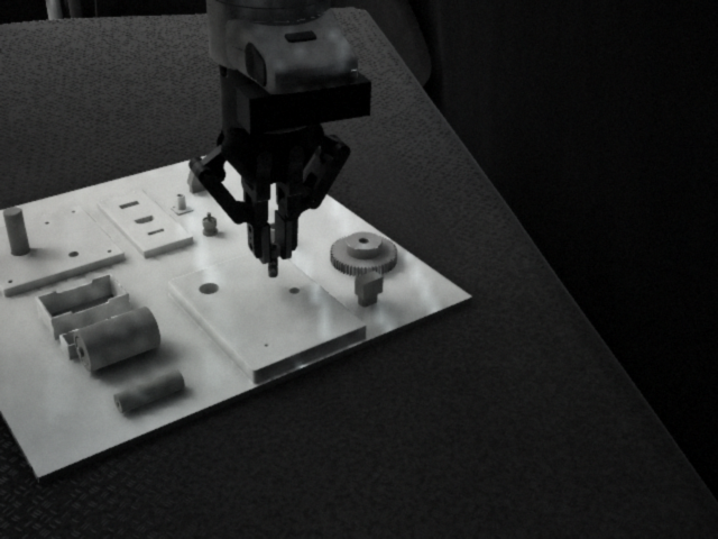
How far away does the gray rectangular block at (x=369, y=294) sit from the point where this was shot, in inches?
30.4 inches

Is the large gray gear at (x=377, y=250) less than 20 inches away from where the picture was taken?
No

If I'm looking through this camera, how far away is the spot at (x=200, y=533), in inches?
22.7 inches

Determine whether the gray peg at (x=19, y=235) is positioned at a distance of less than 20 inches from the camera.
No

Let me know the depth of the large gray cylinder at (x=108, y=347). Measure in inches.
27.2 inches

Can you see whether the thin gray cylinder at (x=141, y=394) or the spot at (x=160, y=295) is farther from the camera?
The spot at (x=160, y=295)

Which has the larger distance to the camera, the spot at (x=392, y=91) or the spot at (x=210, y=49)?
The spot at (x=392, y=91)

How far away from the viewer does the spot at (x=60, y=139) sit, in inches?
42.3 inches

